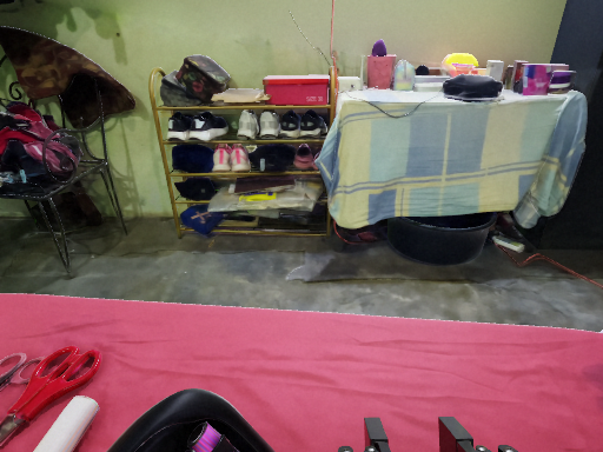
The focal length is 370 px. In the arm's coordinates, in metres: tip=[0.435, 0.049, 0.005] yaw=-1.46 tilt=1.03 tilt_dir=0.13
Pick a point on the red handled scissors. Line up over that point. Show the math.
Red handled scissors: pixel (44, 391)
Going straight down, the gripper lands: below the image
Offset right in the image ≈ -0.272 m
Offset up in the image ≈ 0.101 m
Image right, in the arm's axes = (cos(yaw), sin(yaw)) = (cos(-1.46), sin(-1.46)) = (0.111, -0.994)
Image up, in the arm's axes = (-sin(yaw), cos(yaw)) = (0.994, 0.111)
Move = offset right × image right + offset up × image up = -0.272 × (0.111, -0.994) + 0.101 × (0.994, 0.111) = (0.070, 0.282) m
Target = tip + move = (0.435, 0.049) + (0.070, 0.282) = (0.505, 0.331) m
Distance to move = √(0.070² + 0.282²) = 0.291 m
Already lined up (within 0.02 m)? 0.291 ≥ 0.02, so no
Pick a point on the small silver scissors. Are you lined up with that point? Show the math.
Small silver scissors: pixel (17, 370)
Going straight down, the gripper lands: below the image
Offset right in the image ≈ -0.318 m
Offset up in the image ≈ 0.130 m
Image right, in the arm's axes = (cos(yaw), sin(yaw)) = (cos(-1.46), sin(-1.46)) = (0.111, -0.994)
Image up, in the arm's axes = (-sin(yaw), cos(yaw)) = (0.994, 0.111)
Move = offset right × image right + offset up × image up = -0.318 × (0.111, -0.994) + 0.130 × (0.994, 0.111) = (0.094, 0.331) m
Target = tip + move = (0.435, 0.049) + (0.094, 0.331) = (0.529, 0.380) m
Distance to move = √(0.094² + 0.331²) = 0.344 m
Lined up (within 0.02 m)? 0.344 ≥ 0.02, so no
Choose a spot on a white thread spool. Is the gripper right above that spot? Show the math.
White thread spool: pixel (77, 417)
Going straight down, the gripper lands: below the image
Offset right in the image ≈ -0.220 m
Offset up in the image ≈ 0.068 m
Image right, in the arm's axes = (cos(yaw), sin(yaw)) = (cos(-1.46), sin(-1.46)) = (0.111, -0.994)
Image up, in the arm's axes = (-sin(yaw), cos(yaw)) = (0.994, 0.111)
Move = offset right × image right + offset up × image up = -0.220 × (0.111, -0.994) + 0.068 × (0.994, 0.111) = (0.043, 0.226) m
Target = tip + move = (0.435, 0.049) + (0.043, 0.226) = (0.478, 0.275) m
Distance to move = √(0.043² + 0.226²) = 0.230 m
Lined up (within 0.02 m)? 0.230 ≥ 0.02, so no
